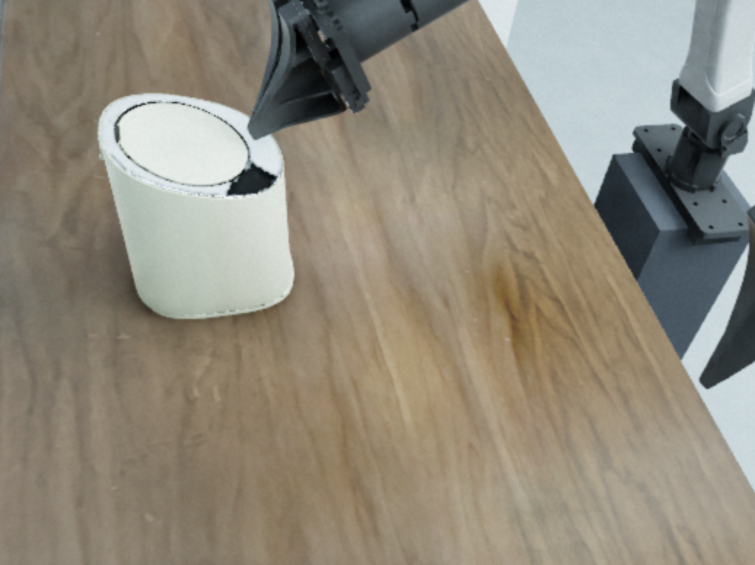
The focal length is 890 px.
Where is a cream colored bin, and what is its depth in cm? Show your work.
Position in the image: (182, 140)
Edge pixels: (186, 97), (203, 314)
Size in the image = √((203 - 186)² + (314 - 97)²) = 218 px
True size ≈ 18.2 cm
Distance = focal length · true size / size in the image = 890 · 18.2 / 218 = 74.3 cm
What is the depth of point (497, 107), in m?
1.043
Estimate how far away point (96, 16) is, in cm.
104.8
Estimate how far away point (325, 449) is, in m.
0.696
